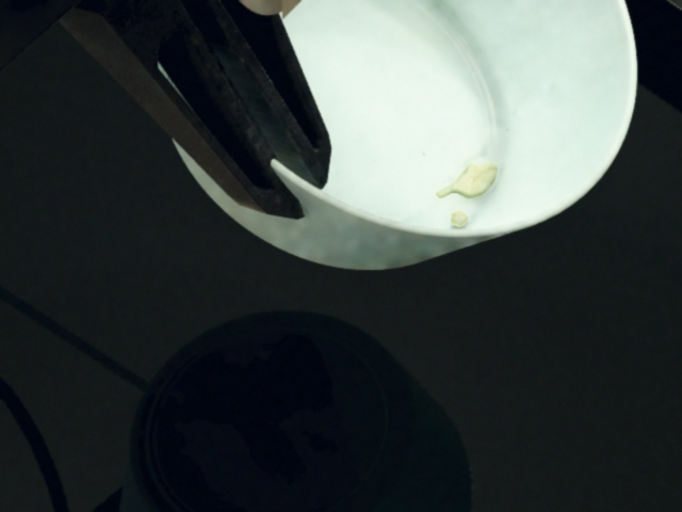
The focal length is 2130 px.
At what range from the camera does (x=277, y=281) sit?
59.1cm

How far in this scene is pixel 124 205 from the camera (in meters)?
0.598

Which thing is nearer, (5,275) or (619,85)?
(619,85)

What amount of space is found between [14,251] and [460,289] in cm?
12.4

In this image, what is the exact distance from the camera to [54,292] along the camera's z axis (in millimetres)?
580

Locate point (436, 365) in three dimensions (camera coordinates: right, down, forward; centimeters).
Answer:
(2.6, 3.0, 58.2)

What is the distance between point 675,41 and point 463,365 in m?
0.130

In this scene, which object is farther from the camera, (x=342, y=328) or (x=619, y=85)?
(x=342, y=328)

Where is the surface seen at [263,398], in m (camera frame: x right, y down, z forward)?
(-0.021, 0.038, 0.570)

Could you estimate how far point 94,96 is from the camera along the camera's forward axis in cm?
61.7

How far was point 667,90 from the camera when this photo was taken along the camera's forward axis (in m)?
0.643

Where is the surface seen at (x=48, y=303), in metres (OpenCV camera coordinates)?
(-0.079, 0.013, 0.578)

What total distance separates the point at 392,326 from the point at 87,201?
0.093 meters

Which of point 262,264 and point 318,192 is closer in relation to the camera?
point 318,192

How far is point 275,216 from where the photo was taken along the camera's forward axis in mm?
473

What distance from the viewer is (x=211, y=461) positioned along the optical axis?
0.559m

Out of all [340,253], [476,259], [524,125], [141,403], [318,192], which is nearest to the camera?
[318,192]

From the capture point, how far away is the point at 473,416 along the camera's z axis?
57.5cm

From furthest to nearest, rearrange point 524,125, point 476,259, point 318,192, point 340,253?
point 476,259 > point 524,125 > point 340,253 > point 318,192

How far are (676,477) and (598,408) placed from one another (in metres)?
0.028

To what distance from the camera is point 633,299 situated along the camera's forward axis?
0.601 metres

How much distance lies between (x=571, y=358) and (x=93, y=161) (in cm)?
14.6

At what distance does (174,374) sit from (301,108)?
138 mm
